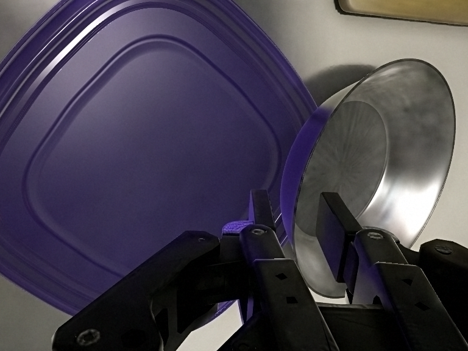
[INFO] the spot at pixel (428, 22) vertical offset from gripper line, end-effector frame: 78 millimeters up
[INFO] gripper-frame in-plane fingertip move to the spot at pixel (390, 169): 79 millimeters right, then 11 millimeters down
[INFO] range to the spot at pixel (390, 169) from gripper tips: 117 millimeters
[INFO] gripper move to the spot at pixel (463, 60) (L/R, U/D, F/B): 124 millimeters right, then 56 millimeters up, then 113 millimeters forward
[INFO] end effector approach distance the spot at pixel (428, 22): 100 millimeters
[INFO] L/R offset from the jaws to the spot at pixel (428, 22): 91 millimeters right
